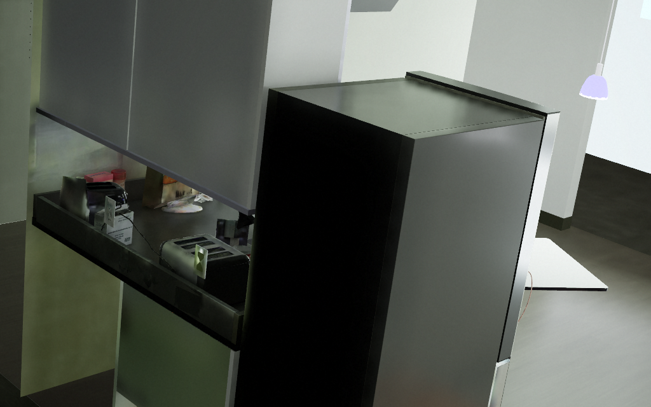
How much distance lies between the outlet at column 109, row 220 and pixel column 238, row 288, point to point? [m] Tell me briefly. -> 0.60 m
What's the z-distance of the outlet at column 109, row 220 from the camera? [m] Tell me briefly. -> Estimated at 3.89 m.
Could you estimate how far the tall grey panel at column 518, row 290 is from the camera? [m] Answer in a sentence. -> The camera is 3.44 m from the tall grey panel at column 518, row 290.
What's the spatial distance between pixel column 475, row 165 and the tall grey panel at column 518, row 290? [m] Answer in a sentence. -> They're about 0.62 m apart.
